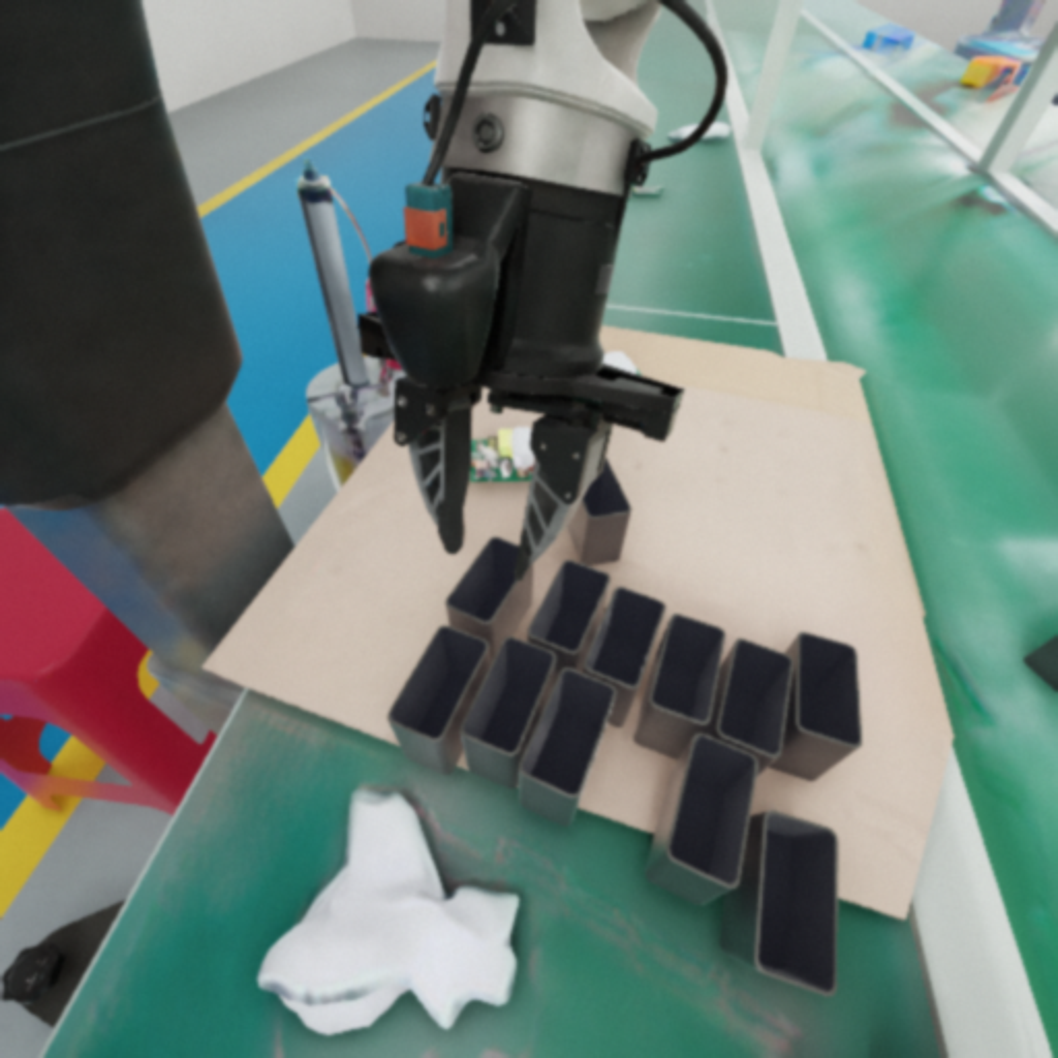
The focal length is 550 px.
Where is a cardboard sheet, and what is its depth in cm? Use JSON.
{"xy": [709, 370], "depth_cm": 53.3}
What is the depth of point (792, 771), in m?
0.279
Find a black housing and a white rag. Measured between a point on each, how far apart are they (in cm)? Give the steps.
Black housing: at (788, 914), depth ≈ 24.3 cm
White rag: at (354, 978), depth ≈ 20.9 cm
Gap across the image ≈ 18.2 cm
Depth gap = 24.3 - 20.9 = 3.4 cm
Distance = √(gap across the image² + depth gap²) = √(18.2² + 3.4²) = 18.5 cm
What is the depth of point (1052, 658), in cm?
32.4
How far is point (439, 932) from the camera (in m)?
0.226
